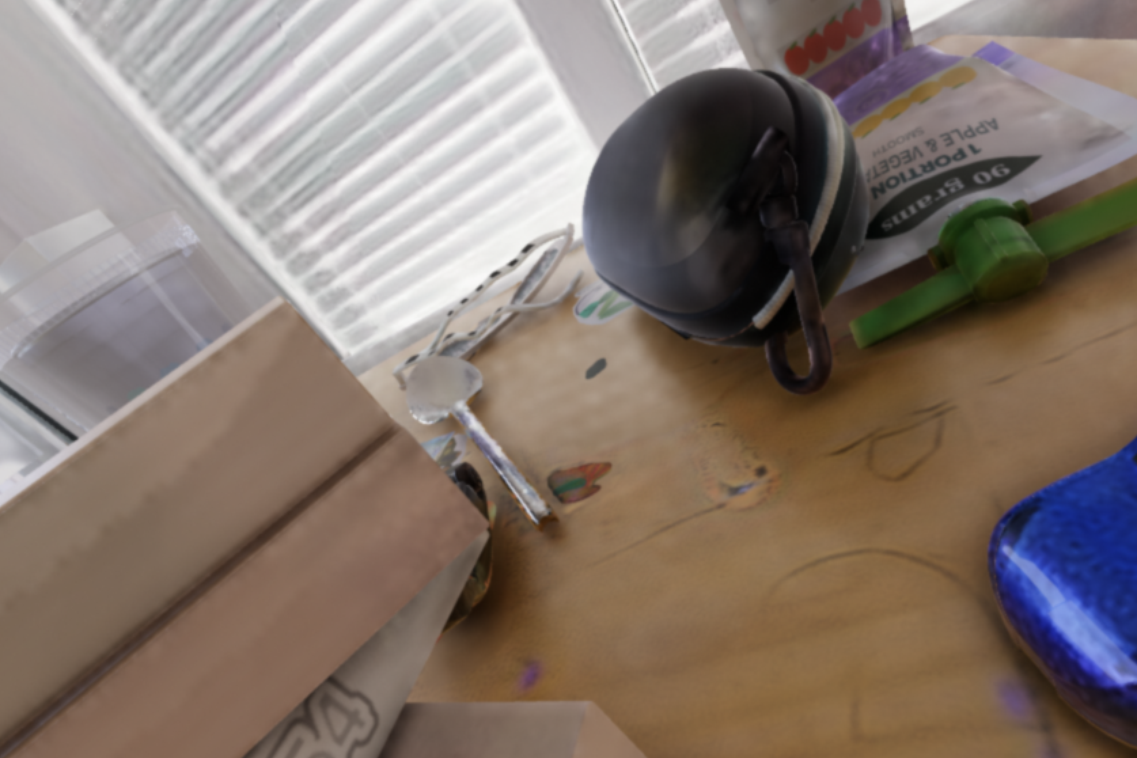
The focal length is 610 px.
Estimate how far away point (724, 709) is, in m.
0.099
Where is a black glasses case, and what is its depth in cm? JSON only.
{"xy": [772, 184], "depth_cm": 13.2}
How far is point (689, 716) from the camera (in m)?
0.101
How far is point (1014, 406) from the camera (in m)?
0.114
